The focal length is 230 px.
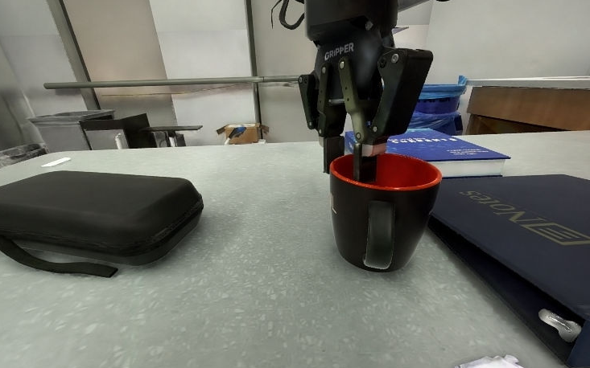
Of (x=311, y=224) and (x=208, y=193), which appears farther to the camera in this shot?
(x=208, y=193)

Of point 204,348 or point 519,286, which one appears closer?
point 204,348

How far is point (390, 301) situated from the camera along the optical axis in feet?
0.584

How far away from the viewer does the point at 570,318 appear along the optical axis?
0.158m

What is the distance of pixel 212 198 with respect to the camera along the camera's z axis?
34.6 centimetres

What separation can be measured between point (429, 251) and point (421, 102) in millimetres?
1380

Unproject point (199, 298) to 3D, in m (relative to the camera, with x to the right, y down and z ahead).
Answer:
(-0.076, 0.091, 0.185)

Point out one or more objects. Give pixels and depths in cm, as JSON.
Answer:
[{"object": "black zip case", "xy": [134, 234], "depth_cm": 19.7}, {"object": "black mug", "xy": [370, 227], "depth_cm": 15.4}]

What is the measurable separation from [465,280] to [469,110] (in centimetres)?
149.9

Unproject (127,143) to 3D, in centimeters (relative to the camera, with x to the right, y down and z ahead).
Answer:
(-109.2, -26.5, 152.1)

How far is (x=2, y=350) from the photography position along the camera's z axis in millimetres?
152

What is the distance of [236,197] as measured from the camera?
0.346 metres

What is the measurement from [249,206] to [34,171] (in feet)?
1.648

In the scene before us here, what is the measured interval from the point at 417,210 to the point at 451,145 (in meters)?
0.347

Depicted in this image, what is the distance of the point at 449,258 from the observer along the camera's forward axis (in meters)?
0.219

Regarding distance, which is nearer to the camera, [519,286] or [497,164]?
[519,286]

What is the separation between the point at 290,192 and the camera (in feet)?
1.169

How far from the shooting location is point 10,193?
242 mm
